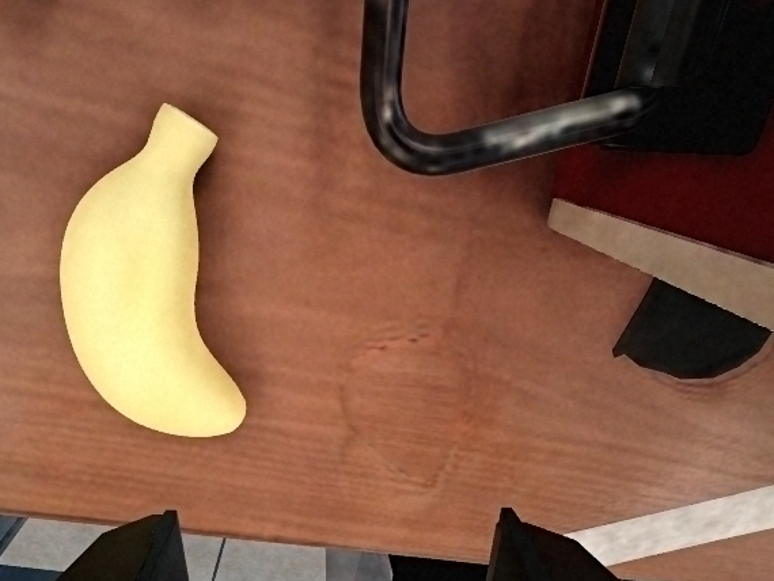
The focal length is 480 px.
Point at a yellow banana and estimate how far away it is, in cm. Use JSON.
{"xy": [136, 344], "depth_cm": 12.4}
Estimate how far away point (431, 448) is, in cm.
17.6
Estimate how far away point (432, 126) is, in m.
0.133
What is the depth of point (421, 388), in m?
0.166
